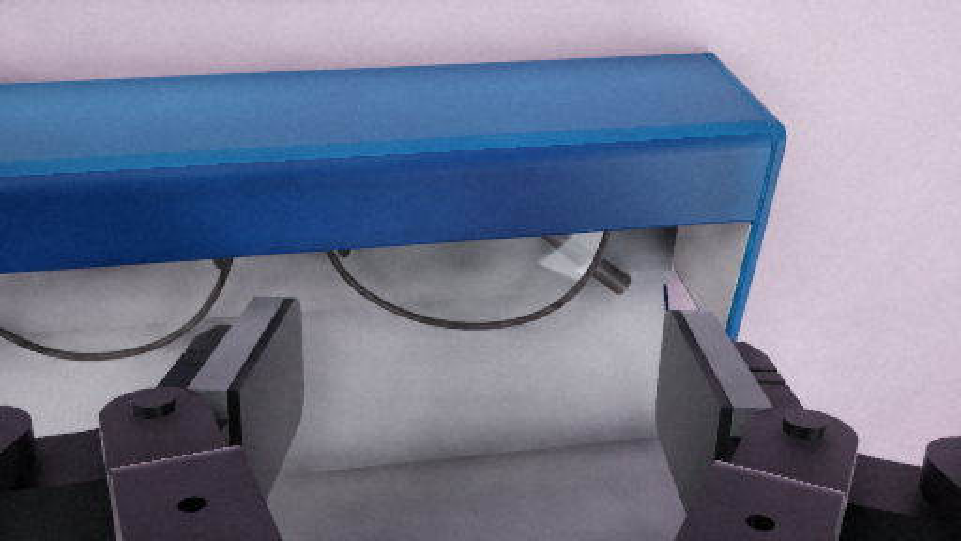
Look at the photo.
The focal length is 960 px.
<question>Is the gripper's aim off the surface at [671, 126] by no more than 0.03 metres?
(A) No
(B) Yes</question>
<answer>(A)</answer>
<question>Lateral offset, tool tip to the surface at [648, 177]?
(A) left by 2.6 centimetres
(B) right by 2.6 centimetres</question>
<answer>(B)</answer>
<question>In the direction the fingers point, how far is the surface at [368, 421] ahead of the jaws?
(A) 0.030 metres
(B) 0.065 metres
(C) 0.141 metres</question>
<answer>(A)</answer>
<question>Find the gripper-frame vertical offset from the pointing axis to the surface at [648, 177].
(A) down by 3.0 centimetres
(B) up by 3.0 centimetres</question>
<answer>(B)</answer>
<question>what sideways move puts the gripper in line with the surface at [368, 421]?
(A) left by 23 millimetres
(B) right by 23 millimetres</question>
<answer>(A)</answer>
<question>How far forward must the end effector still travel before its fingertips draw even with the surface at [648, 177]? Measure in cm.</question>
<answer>0.5 centimetres.</answer>
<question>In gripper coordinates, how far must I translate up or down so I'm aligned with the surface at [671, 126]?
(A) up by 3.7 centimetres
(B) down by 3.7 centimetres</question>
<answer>(A)</answer>
